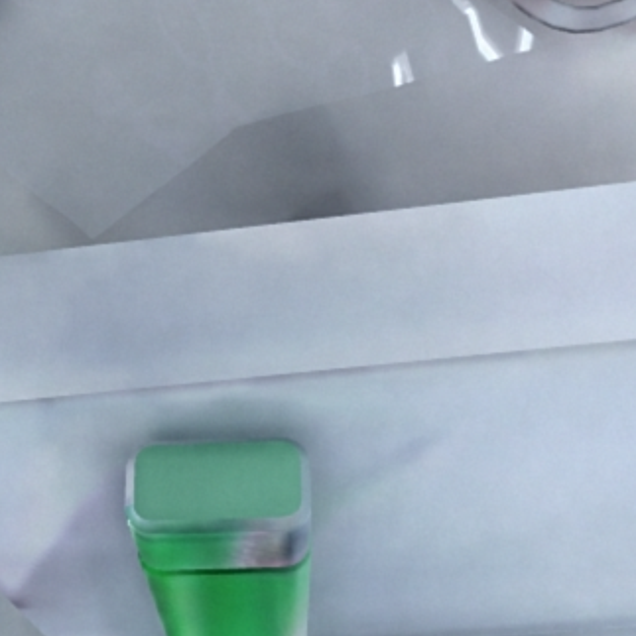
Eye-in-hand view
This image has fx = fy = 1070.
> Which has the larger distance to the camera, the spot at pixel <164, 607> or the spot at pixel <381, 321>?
the spot at pixel <164, 607>
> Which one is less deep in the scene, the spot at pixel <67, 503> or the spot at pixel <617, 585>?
the spot at pixel <67, 503>
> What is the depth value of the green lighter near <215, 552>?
approx. 11.5 cm
